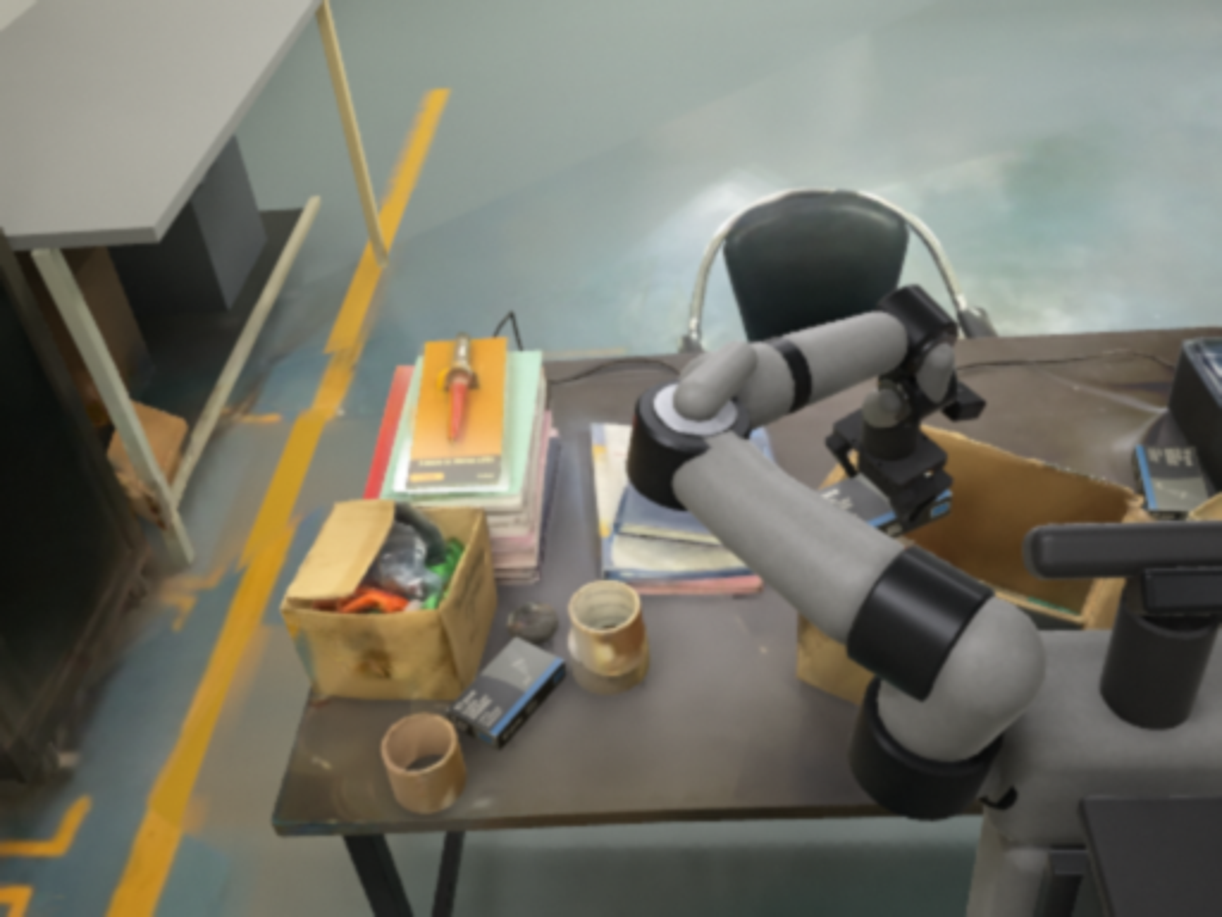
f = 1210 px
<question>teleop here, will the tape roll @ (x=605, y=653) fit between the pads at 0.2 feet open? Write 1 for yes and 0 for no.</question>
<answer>0</answer>
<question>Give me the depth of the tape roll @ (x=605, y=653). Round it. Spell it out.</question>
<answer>Five feet.</answer>
